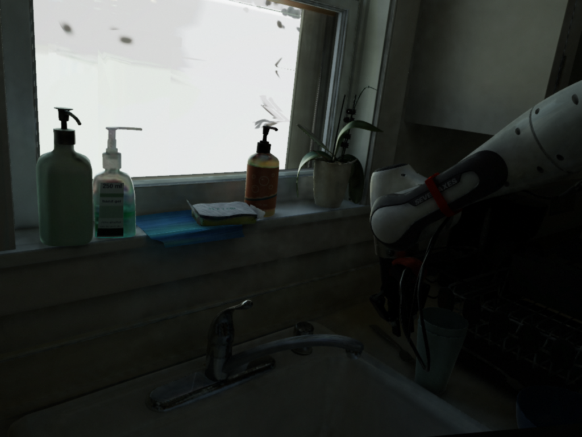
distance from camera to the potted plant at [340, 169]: 1.060 m
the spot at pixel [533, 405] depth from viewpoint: 0.833 m
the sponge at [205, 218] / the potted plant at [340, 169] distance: 0.347 m
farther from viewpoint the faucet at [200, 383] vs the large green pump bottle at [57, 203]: the faucet
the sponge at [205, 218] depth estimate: 0.862 m
